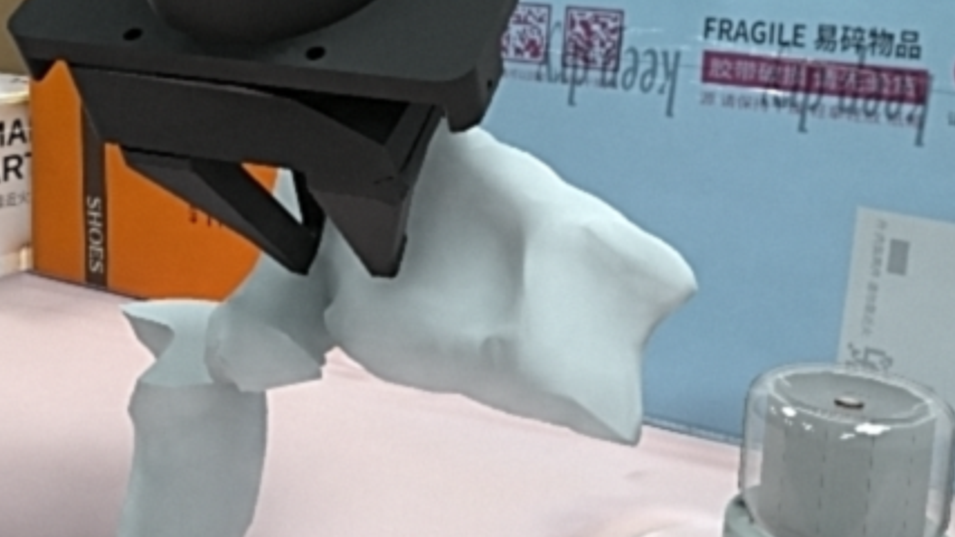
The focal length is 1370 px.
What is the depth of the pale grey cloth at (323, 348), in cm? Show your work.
True span ≈ 13.2 cm
Endpoints: (127, 410), (664, 243)
Span in pixels = √((664 - 127)² + (410 - 243)²) = 562 px
Depth = focal length × true span / span in pixels = 1370 × 13.2 / 562 = 32.2 cm
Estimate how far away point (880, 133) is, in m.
0.469
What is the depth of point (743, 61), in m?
0.491
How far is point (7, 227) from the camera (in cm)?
68.6
